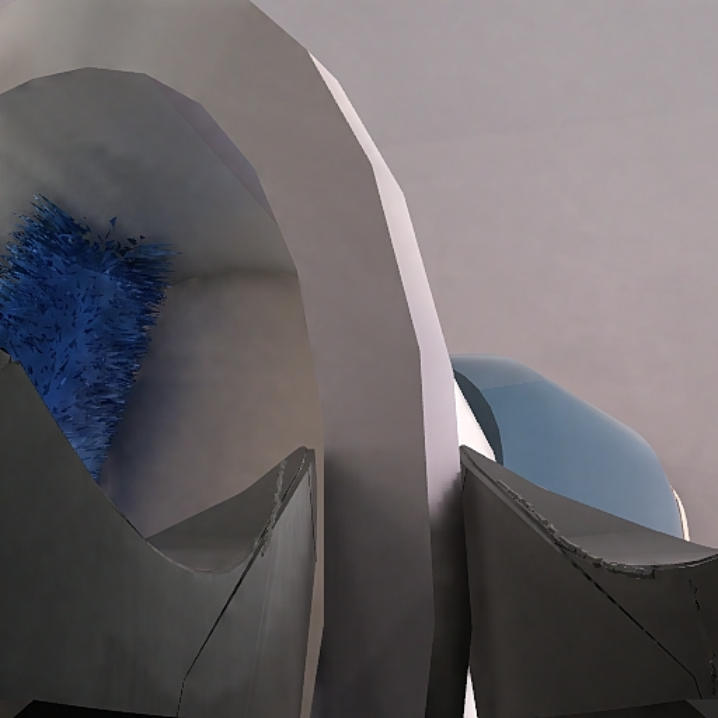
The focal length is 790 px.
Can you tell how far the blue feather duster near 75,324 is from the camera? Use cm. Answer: Its depth is about 28.7 cm.
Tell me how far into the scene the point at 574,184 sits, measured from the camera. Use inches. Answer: I'd estimate 24.6 in.
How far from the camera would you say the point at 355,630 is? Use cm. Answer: Looks like 11.2 cm.
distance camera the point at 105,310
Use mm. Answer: Its depth is about 292 mm.
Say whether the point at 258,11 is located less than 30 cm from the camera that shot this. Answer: Yes
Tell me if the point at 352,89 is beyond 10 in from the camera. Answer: Yes
